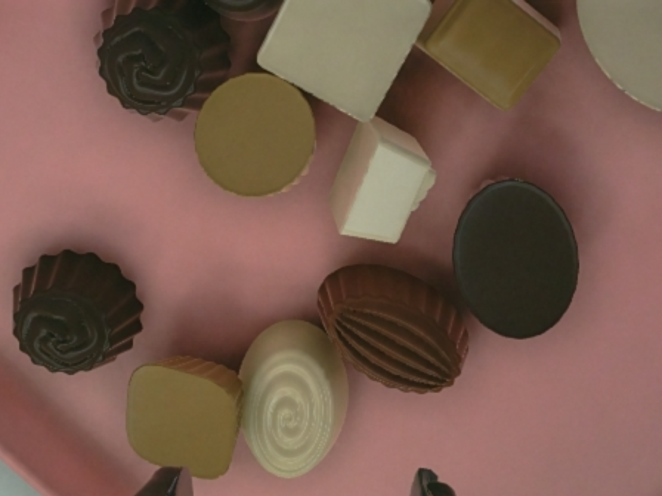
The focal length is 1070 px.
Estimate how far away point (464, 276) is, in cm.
23.1
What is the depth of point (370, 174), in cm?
21.6
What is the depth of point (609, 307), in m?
0.250
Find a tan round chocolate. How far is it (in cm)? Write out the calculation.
Location: (238, 133)
Opposite edges: (254, 72), (254, 197)
Size in pixels = 197 - 72 = 125 px
Physical size ≈ 2.6 cm
Depth = focal length * physical size / size in pixels = 1070 * 2.6 / 125 = 22.3 cm
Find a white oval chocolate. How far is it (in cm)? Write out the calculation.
Location: (315, 399)
Opposite edges: (289, 320), (298, 475)
Size in pixels = sqrt((298 - 289)^2 + (475 - 320)^2) = 155 px
Physical size ≈ 3.8 cm
Depth = focal length * physical size / size in pixels = 1070 * 3.8 / 155 = 26.2 cm
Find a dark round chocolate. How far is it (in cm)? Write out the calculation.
Location: (77, 335)
Opposite edges: (12, 312), (141, 312)
Size in pixels = 141 - 12 = 129 px
Physical size ≈ 3.0 cm
Depth = focal length * physical size / size in pixels = 1070 * 3.0 / 129 = 24.9 cm
